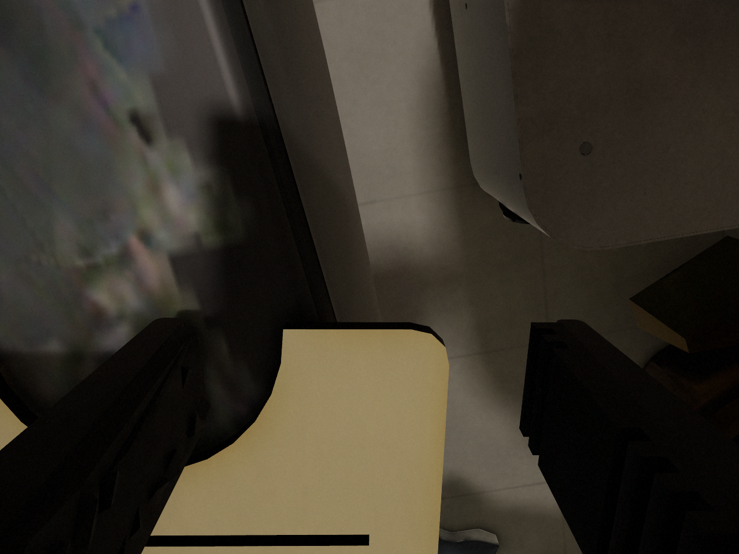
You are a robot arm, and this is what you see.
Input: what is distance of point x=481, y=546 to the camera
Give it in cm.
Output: 102.8
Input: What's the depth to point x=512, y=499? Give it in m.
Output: 1.025
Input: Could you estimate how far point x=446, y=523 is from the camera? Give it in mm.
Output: 1041
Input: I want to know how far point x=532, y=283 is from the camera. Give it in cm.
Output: 88.7
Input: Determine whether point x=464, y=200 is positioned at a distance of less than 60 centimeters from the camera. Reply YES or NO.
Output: NO.
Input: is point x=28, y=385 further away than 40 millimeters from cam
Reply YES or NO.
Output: YES.
